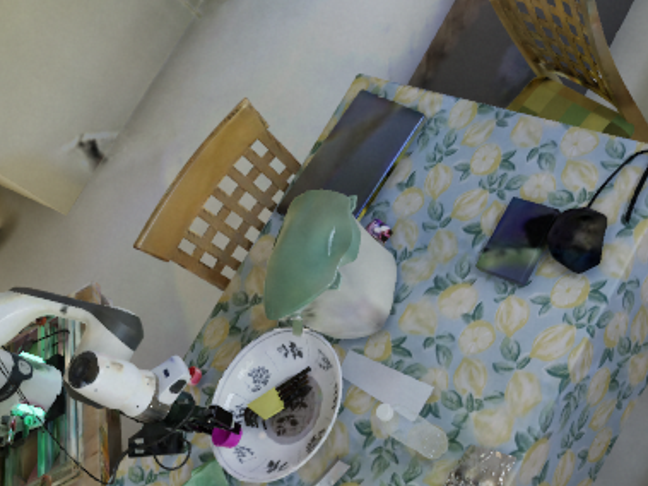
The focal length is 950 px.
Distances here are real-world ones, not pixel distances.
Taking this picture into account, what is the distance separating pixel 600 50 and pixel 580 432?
2.707ft

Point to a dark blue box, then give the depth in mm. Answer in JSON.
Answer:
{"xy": [527, 238], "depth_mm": 1828}

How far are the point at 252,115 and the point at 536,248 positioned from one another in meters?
0.792

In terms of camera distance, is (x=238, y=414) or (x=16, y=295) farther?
(x=238, y=414)

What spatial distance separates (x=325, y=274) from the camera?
70.47 inches

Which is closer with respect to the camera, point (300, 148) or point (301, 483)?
point (301, 483)

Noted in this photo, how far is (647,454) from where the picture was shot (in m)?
2.296

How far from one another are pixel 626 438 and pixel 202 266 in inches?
44.88

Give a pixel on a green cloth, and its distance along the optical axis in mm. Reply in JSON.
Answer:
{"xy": [202, 483], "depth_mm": 2020}

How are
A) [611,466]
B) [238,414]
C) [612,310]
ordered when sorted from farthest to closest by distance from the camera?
1. [611,466]
2. [238,414]
3. [612,310]

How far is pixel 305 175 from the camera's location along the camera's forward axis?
228.5cm

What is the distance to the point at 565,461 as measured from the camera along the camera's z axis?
5.780 feet

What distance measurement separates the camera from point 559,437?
5.648 feet

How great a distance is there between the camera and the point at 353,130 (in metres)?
2.261

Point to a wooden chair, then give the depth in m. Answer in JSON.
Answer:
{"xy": [200, 182], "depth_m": 2.273}

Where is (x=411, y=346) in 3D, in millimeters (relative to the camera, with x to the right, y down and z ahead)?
(176, 208, 1900)

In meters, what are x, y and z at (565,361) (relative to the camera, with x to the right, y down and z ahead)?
(0.436, 0.215, 1.691)

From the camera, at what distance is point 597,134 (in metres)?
1.879

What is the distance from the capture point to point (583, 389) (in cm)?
173.1

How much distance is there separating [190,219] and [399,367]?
67.1 centimetres
